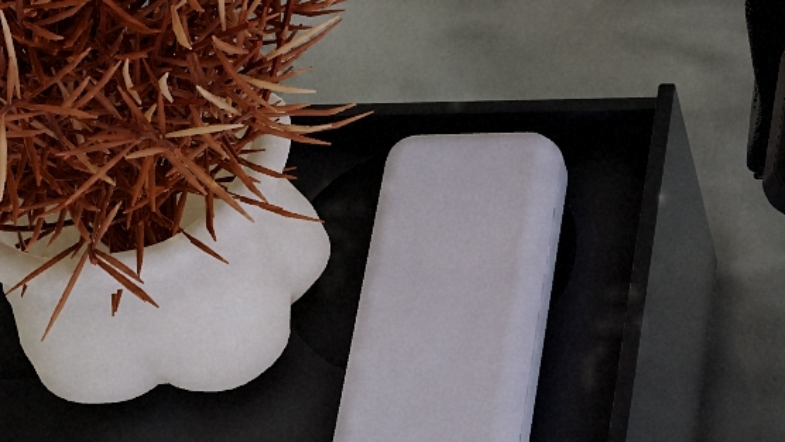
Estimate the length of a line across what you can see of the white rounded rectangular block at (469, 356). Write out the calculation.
Physical size ≈ 5.0 cm
Edges: (351, 339), (539, 367)
Apparent size = √((539 − 351)² + (367 − 339)²) = 190 px
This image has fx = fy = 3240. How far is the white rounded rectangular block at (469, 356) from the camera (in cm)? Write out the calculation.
Distance from the camera = focal length × physical size ÷ apparent size = 3240 × 5.0 ÷ 190 = 85.3 cm
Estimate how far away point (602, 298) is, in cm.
86.5
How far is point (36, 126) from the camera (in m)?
0.777
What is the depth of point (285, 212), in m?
0.820
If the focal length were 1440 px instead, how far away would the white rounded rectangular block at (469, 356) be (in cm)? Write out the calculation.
Distance from the camera = focal length × physical size ÷ apparent size = 1440 × 5.0 ÷ 190 = 37.9 cm
